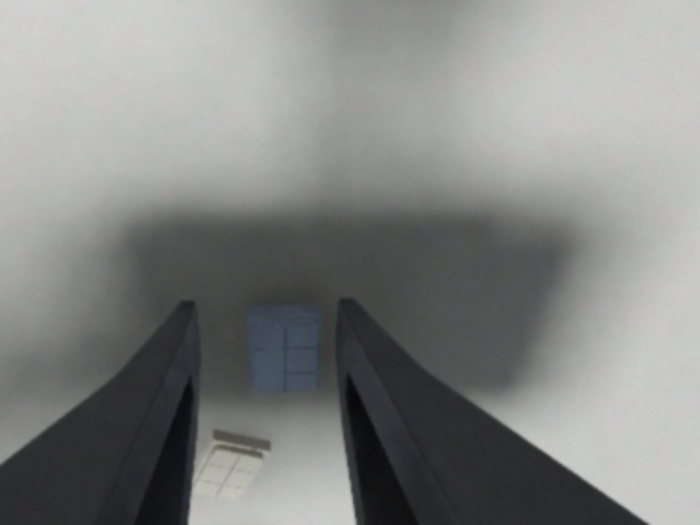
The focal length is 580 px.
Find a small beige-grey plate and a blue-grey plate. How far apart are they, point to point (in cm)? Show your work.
Small beige-grey plate: pixel (233, 472), depth: about 15.4 cm
Blue-grey plate: pixel (280, 336), depth: about 12.3 cm
Gap across the image: about 4.2 cm
Depth gap = 15.4 - 12.3 = 3.1 cm
Total distance = sqrt(gap across the image^2 + depth gap^2) = sqrt(4.2^2 + 3.1^2) = 5.2 cm
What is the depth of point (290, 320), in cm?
12.2
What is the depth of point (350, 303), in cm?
11.0
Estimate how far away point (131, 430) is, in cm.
6.8
